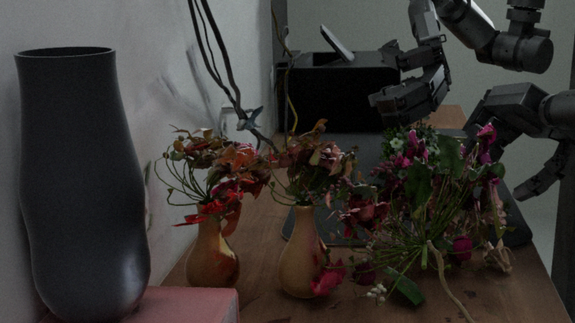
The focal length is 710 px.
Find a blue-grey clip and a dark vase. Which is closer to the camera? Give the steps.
Blue-grey clip: pixel (239, 126), depth ≈ 119.0 cm
Dark vase: pixel (70, 256), depth ≈ 54.7 cm
Compare the depths: 54.7 < 119.0
Answer: dark vase
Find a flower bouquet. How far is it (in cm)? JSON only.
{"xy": [304, 159], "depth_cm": 85.2}
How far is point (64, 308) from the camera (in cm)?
56.5
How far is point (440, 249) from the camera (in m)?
1.01
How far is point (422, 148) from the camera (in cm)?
91.9
